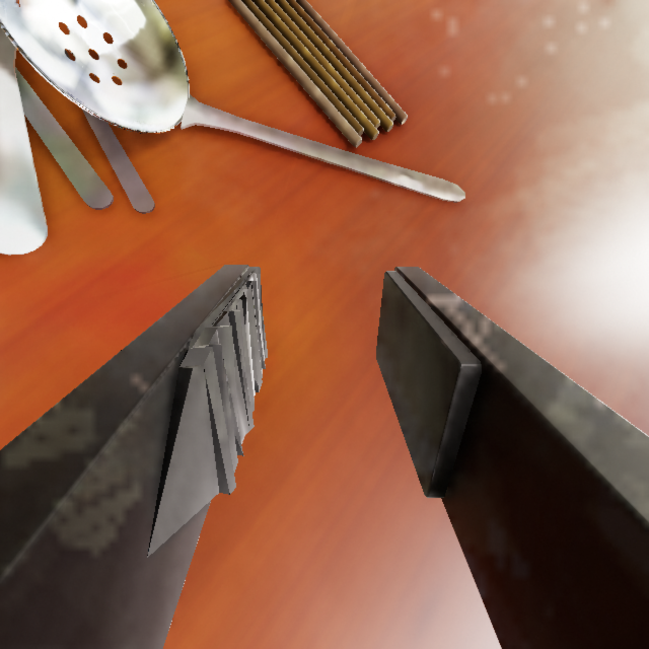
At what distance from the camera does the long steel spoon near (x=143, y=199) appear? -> 132 millimeters
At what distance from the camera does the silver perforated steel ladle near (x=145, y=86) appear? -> 145 millimeters
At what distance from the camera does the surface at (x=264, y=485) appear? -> 120 millimeters
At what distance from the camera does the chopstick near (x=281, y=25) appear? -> 176 millimeters
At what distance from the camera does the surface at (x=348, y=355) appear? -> 143 millimeters
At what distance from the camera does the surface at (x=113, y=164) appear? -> 132 millimeters
